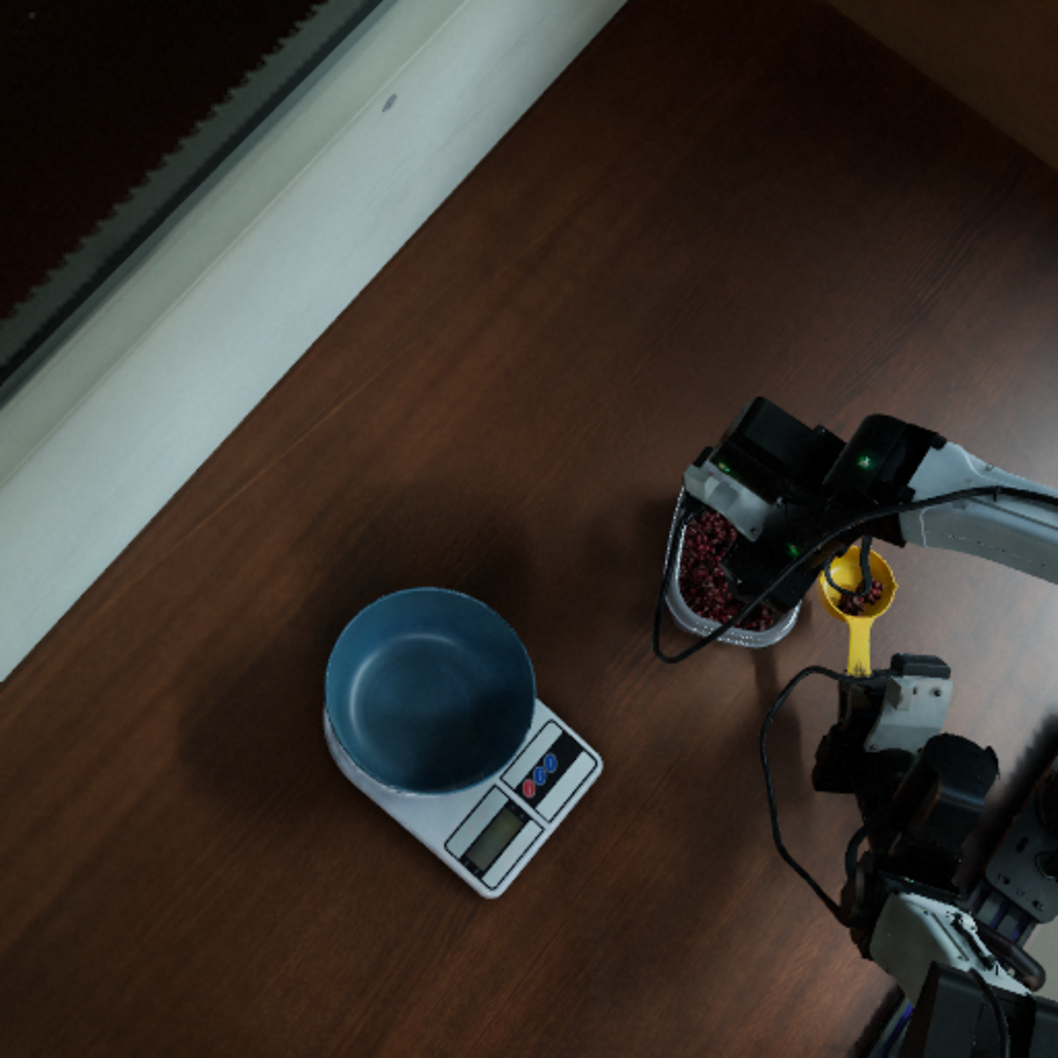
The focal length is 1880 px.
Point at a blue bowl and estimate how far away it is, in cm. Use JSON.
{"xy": [465, 713], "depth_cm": 153.4}
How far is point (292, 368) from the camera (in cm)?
165.2
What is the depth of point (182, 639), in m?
1.555
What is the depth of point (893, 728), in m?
1.468
